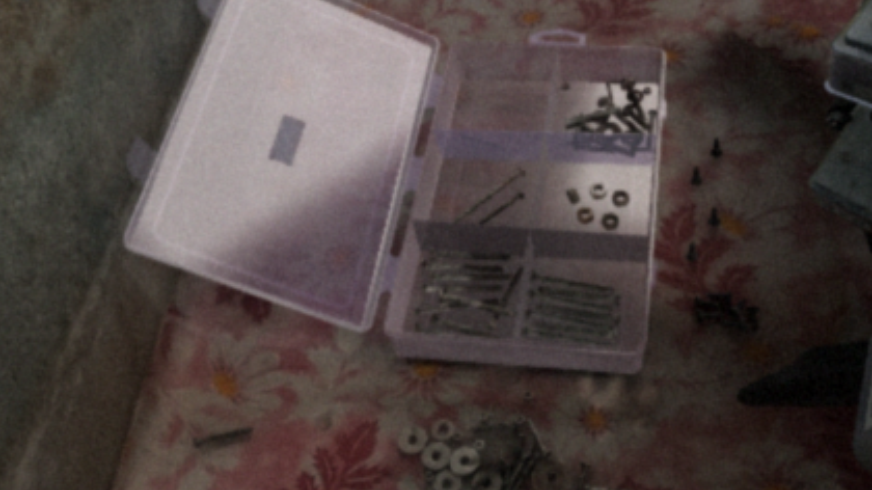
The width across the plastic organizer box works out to 31.7 cm.
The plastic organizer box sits 79.8 cm from the camera.
